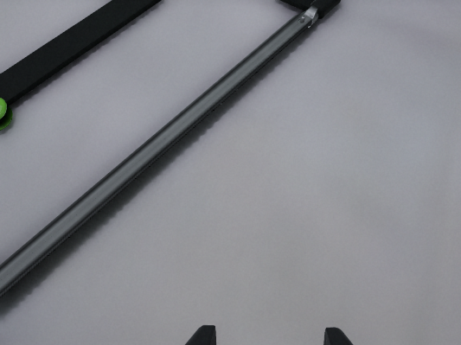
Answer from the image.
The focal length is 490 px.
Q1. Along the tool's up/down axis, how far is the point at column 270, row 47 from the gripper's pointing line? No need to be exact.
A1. Go 3 centimeters up.

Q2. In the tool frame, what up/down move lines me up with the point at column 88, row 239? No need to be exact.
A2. Go 4 centimeters down.

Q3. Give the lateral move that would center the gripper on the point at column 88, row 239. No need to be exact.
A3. 8 centimeters left, more or less.

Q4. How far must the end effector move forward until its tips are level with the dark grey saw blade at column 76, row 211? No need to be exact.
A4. Roughly 10 centimeters ahead of the tips.

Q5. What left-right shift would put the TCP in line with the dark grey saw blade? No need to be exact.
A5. Close to 8 centimeters left.

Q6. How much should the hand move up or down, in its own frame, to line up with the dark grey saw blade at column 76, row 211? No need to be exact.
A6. Move 2 centimeters down.

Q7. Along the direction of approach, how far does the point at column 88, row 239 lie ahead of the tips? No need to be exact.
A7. 10 centimeters more.

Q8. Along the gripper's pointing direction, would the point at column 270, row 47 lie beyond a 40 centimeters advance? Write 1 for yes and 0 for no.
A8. 0

